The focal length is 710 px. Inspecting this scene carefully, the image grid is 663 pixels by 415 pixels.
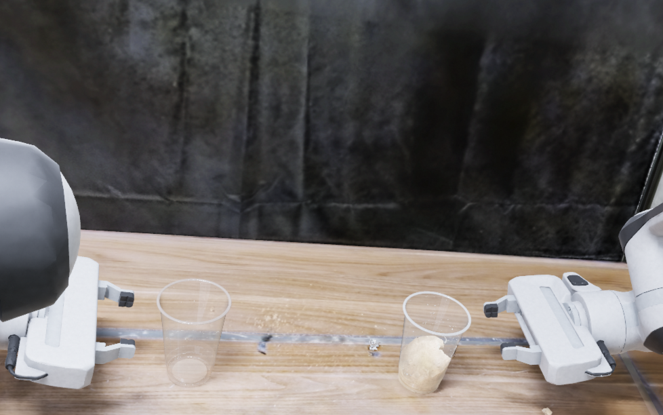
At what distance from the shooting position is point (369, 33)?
3.744 ft

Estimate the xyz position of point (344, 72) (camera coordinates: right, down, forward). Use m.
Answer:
(0.020, -0.221, 1.162)

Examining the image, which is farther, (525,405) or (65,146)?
(65,146)

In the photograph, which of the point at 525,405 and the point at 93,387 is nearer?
the point at 93,387

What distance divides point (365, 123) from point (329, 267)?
0.848 feet

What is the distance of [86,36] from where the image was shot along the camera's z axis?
106.4 centimetres

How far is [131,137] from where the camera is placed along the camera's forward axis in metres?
1.159

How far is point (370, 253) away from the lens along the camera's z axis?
4.281 ft

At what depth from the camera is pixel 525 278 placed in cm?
105.4

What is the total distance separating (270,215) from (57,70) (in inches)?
16.76

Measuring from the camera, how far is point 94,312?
85.6 centimetres

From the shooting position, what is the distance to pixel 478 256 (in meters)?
1.354

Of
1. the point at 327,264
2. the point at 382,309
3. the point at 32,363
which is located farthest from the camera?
the point at 327,264

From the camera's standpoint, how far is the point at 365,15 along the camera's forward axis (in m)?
1.125

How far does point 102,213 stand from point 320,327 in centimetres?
43.4

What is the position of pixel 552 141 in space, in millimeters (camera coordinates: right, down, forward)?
(405, -121, 1304)

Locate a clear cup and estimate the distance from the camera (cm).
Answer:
(442, 319), 102.0 cm

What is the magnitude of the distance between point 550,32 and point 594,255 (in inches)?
19.59
